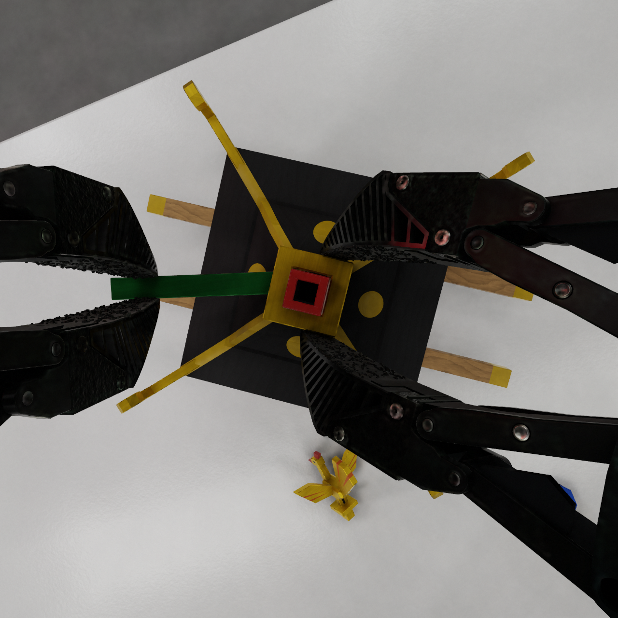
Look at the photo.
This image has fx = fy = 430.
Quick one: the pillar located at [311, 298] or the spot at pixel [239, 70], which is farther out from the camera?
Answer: the spot at pixel [239, 70]
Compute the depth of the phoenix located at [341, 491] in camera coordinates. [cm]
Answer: 35.7 cm
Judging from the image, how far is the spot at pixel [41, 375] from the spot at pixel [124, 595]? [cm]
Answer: 41.6 cm
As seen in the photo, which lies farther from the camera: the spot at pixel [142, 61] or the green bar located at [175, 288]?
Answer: the spot at pixel [142, 61]
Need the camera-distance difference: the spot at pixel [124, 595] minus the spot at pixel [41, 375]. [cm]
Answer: 30.5 cm
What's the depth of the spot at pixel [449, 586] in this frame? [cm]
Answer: 38.6 cm
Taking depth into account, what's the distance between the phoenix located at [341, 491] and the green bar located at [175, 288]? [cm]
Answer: 24.8 cm
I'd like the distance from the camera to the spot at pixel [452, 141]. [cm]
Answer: 36.0 cm
